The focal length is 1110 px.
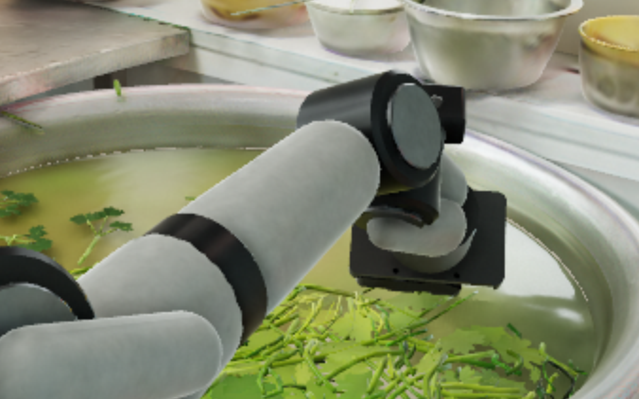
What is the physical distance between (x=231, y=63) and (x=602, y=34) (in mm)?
394

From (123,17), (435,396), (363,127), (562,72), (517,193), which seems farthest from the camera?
(123,17)

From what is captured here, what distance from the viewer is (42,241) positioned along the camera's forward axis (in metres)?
0.87

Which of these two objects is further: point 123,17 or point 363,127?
point 123,17

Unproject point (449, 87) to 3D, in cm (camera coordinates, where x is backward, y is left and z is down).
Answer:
(-77.6, -9.0, -7.8)

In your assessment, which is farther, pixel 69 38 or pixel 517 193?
pixel 69 38

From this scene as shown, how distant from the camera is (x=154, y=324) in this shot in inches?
15.58

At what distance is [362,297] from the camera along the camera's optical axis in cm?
82.1

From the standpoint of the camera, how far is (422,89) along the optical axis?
1.932ft

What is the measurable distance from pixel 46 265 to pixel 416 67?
79.0 cm

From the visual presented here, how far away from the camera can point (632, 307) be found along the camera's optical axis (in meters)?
0.74

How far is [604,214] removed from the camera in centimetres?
87.2

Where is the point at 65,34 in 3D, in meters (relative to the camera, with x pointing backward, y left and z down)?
(-1.153, 0.269, -0.174)

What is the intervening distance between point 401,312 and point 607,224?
0.18 metres

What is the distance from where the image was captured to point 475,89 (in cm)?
106.3

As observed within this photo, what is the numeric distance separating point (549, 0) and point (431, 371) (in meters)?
0.52

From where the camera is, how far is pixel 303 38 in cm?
120.3
